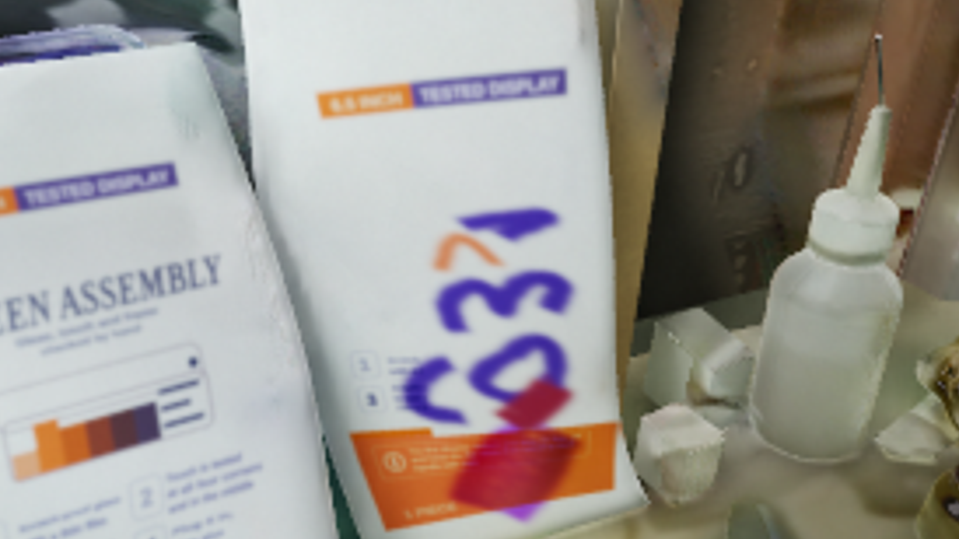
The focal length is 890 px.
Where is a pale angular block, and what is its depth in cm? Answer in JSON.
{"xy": [715, 369], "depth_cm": 28.2}
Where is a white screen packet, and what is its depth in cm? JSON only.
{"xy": [442, 460], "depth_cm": 23.9}
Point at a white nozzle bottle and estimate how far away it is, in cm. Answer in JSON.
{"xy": [845, 362], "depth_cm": 26.7}
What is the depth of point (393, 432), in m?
0.231
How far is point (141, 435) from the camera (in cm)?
18.2
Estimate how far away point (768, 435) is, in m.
0.294
